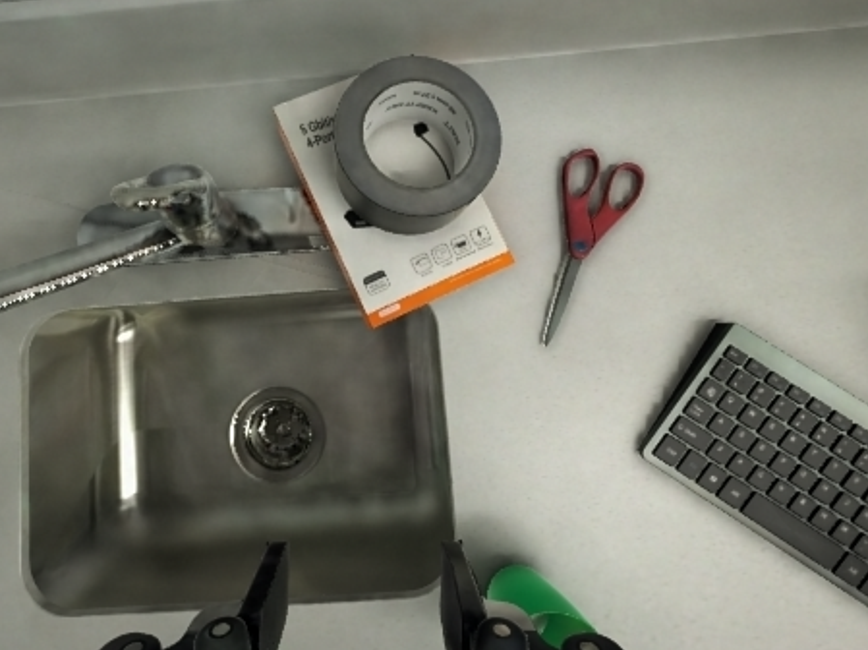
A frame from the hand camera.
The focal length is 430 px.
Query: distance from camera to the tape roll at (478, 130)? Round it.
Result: ~30cm
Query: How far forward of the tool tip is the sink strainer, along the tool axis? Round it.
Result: ~41cm
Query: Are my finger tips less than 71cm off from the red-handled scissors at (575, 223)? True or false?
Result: True
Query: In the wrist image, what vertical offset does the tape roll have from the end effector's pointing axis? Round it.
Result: 21cm up
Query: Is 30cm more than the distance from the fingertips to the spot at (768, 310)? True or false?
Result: False
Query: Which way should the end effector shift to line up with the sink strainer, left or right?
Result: Left
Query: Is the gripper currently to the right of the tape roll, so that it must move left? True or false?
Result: False
